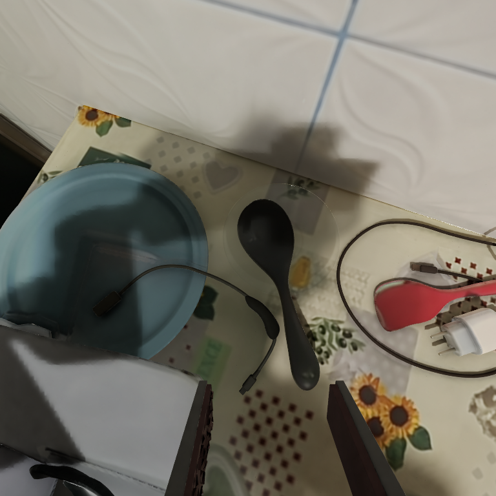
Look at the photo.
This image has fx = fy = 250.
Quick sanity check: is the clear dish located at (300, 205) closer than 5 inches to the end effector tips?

no

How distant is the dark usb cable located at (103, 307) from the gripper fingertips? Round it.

Estimated at 10 inches.

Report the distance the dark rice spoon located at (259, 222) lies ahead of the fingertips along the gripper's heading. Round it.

Roughly 9 inches ahead of the tips.

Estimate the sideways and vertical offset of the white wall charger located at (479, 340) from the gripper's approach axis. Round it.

The alignment correction needed for the white wall charger located at (479, 340) in gripper coordinates is 9 inches to the right and 3 inches down.

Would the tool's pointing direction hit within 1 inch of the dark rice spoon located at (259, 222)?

no

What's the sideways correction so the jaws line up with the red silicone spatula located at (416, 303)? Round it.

For the red silicone spatula located at (416, 303): 7 inches to the right.

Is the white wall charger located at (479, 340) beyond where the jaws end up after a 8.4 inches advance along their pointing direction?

no

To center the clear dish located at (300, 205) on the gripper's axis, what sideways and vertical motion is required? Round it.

The alignment correction needed for the clear dish located at (300, 205) in gripper coordinates is 2 inches to the right and 3 inches up.

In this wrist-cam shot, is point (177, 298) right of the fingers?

no

